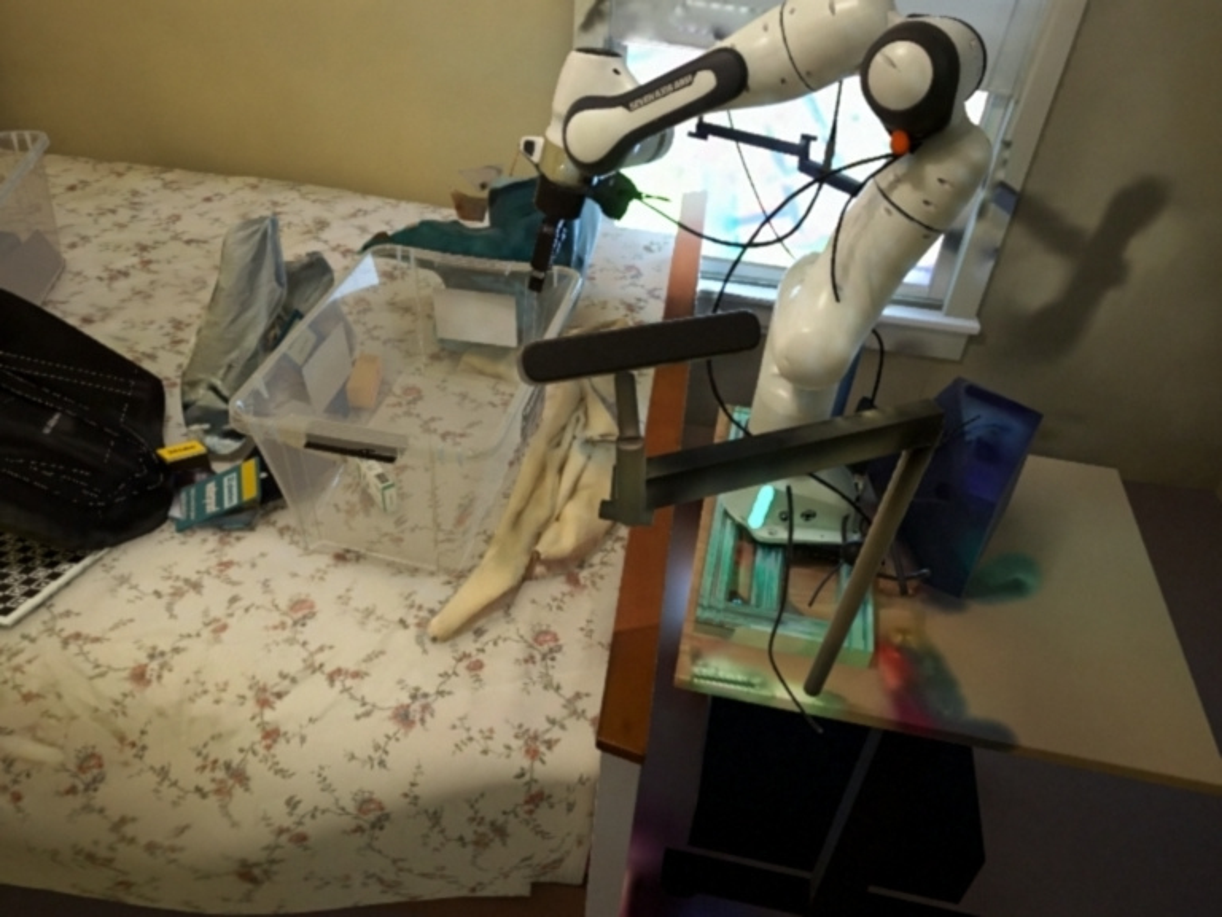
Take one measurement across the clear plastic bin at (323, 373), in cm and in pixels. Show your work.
Actual size ~ 40.3 cm
Edges: (270, 356), (530, 436)
Apparent size = sqrt((530 - 270)**2 + (436 - 356)**2) = 272 px
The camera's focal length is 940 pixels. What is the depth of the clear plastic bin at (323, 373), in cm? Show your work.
Distance = focal length * actual size / apparent size = 940 * 40.3 / 272 = 139.3 cm
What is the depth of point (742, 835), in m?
1.707
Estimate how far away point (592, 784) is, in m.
1.208
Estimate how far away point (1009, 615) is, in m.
1.397
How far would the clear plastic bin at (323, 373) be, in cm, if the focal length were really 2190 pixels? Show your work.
Distance = focal length * actual size / apparent size = 2190 * 40.3 / 272 = 324.5 cm
